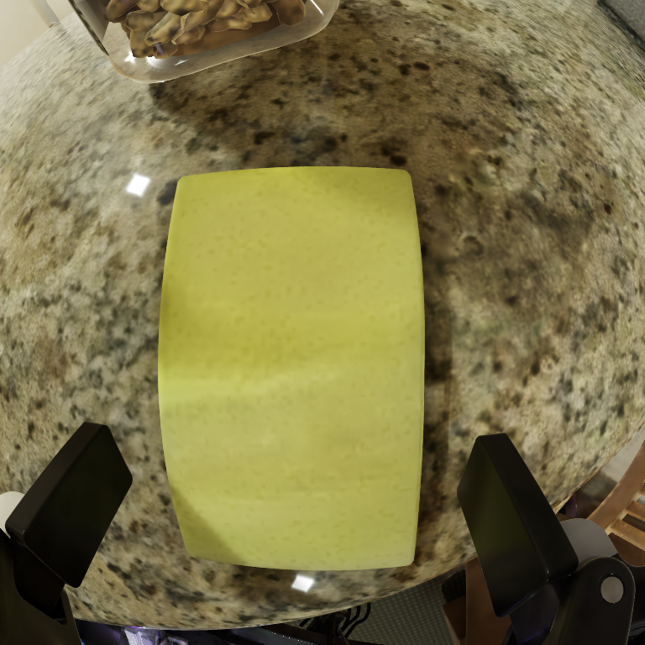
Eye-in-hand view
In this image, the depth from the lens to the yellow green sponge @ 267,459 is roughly 2.7 inches.
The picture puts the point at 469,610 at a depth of 24.1 inches.
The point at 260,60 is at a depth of 4.1 inches.
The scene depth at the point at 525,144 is 3.9 inches.
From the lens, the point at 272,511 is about 2.7 inches away.
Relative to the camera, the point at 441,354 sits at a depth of 3.5 inches.
